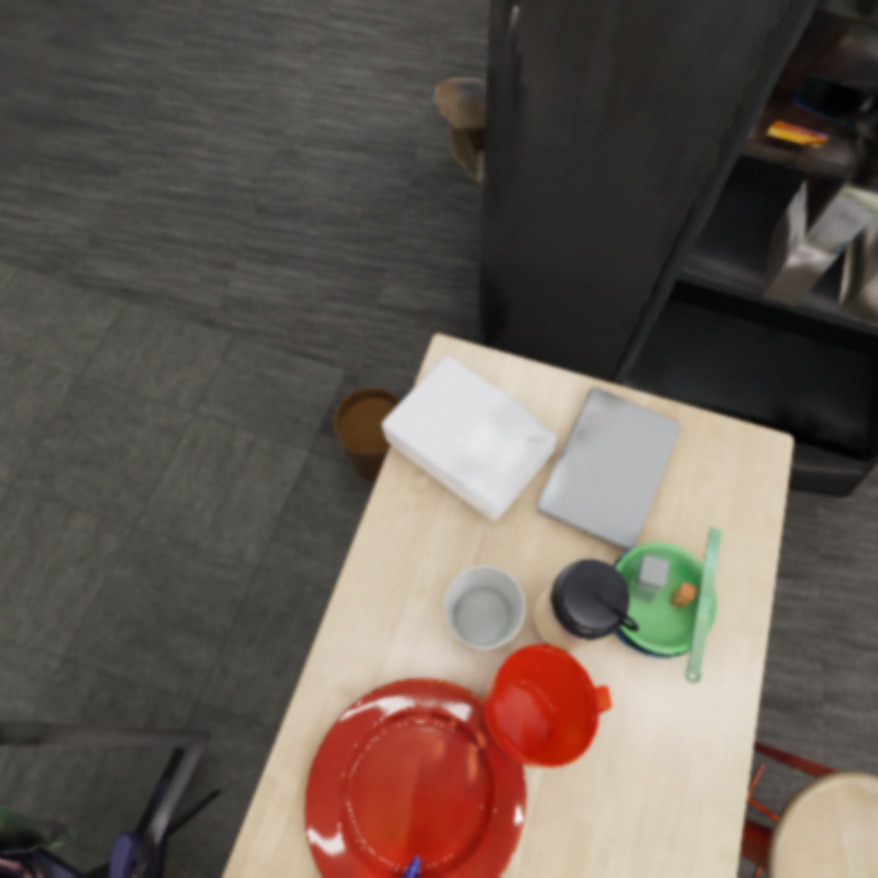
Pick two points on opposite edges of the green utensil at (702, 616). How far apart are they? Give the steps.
Real size ≈ 20.5 cm
Edge pixels: (691, 684), (717, 528)
Size in the image = √((717 − 691)² + (684 − 528)²) = 158 px
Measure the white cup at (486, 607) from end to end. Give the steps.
Real size ≈ 10.1 cm
Edge pixels: (444, 607), (524, 607)
Size in the image = 524 − 444 = 80 px
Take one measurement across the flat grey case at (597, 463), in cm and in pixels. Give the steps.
Real size ≈ 15.0 cm
Edge pixels: (561, 448), (656, 489)
Size in the image = √((656 − 561)² + (489 − 448)²) = 103 px
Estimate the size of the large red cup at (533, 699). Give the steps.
Real size ≈ 13.8 cm
Edge pixels: (499, 669), (587, 747)
Size in the image = √((587 − 499)² + (747 − 669)²) = 118 px
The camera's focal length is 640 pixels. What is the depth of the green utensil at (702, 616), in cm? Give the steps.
Distance = focal length × real size ÷ size in the image = 640 × 20.5 ÷ 158 = 83.0 cm
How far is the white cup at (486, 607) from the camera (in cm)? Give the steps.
Distance = focal length × real size ÷ size in the image = 640 × 10.1 ÷ 80 = 80.8 cm
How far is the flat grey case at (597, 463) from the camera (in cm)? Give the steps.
Distance = focal length × real size ÷ size in the image = 640 × 15.0 ÷ 103 = 93.2 cm
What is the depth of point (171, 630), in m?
1.758
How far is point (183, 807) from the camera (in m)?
1.615
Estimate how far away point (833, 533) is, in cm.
198.9
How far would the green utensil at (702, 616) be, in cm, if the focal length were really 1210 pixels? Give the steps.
Distance = focal length × real size ÷ size in the image = 1210 × 20.5 ÷ 158 = 157.0 cm
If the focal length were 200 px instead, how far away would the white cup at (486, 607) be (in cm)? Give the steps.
Distance = focal length × real size ÷ size in the image = 200 × 10.1 ÷ 80 = 25.2 cm
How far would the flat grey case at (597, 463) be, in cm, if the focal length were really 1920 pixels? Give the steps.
Distance = focal length × real size ÷ size in the image = 1920 × 15.0 ÷ 103 = 279.6 cm
